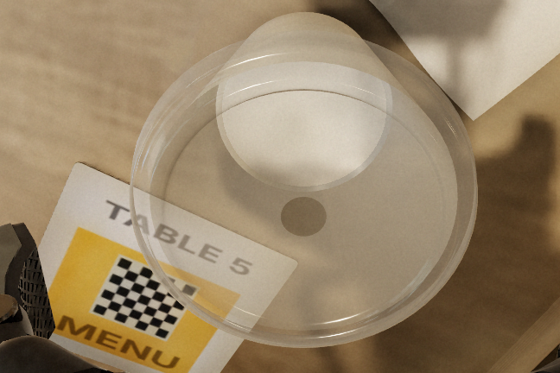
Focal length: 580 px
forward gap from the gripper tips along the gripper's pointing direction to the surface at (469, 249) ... 4 in
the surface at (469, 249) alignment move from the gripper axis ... right: 3 in and down: 3 in
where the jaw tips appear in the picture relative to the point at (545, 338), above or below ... above
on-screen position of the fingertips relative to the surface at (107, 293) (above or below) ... above
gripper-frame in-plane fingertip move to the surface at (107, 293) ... left: 4 in and down: 4 in
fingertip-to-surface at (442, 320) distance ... 7 in
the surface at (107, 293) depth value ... 12 in
